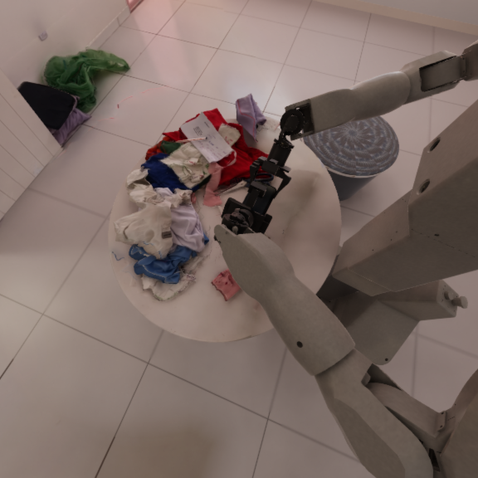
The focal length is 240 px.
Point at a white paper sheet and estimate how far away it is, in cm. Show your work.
Location: (191, 128)
Edge pixels: (196, 147), (216, 131)
Span in pixels = √((216 - 196)² + (147 - 131)²) = 26 px
Physical span ≈ 10.4 cm
Depth = focal length · physical span / span in pixels = 240 · 10.4 / 26 = 96.0 cm
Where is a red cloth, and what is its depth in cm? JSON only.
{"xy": [244, 157], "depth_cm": 96.5}
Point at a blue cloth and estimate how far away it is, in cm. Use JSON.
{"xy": [162, 273], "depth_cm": 75.4}
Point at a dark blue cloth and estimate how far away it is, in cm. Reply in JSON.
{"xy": [167, 179], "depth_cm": 84.6}
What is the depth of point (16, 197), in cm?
163.6
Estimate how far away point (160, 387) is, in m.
1.228
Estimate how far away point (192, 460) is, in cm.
111.5
